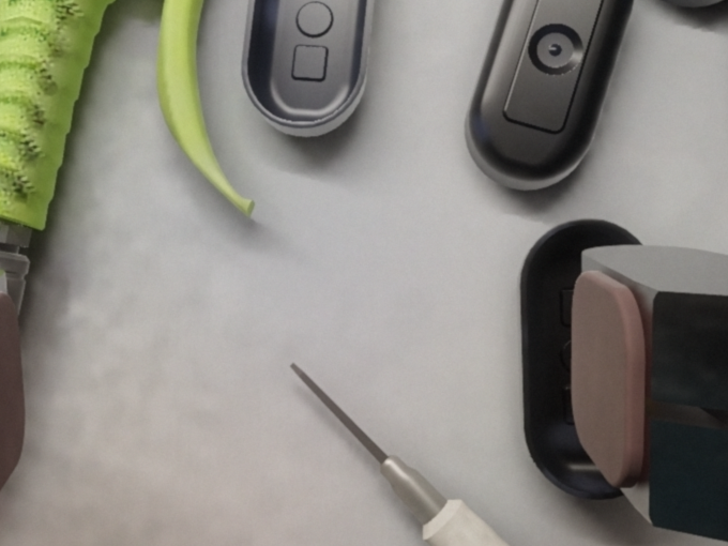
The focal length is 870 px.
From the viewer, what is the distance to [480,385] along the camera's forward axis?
19.6cm

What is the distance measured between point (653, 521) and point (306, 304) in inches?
3.79

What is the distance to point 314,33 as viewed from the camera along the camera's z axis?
0.201 metres

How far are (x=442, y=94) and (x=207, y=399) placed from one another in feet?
0.293

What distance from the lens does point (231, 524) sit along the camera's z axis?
0.643ft

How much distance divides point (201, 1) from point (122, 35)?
0.077 feet

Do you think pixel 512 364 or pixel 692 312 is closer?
pixel 692 312

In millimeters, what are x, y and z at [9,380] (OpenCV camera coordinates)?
(-58, 18, 138)

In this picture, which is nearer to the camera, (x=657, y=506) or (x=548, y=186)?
(x=657, y=506)

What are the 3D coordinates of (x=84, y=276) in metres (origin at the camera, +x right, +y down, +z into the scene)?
(-0.067, 0.001, 0.202)

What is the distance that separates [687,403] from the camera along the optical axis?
0.389ft

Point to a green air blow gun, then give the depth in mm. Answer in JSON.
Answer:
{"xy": [33, 59], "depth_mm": 184}

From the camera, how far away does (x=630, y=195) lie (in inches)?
7.81

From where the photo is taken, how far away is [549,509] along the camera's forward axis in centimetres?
19.4

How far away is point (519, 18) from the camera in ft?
0.621

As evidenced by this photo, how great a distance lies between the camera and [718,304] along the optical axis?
115mm
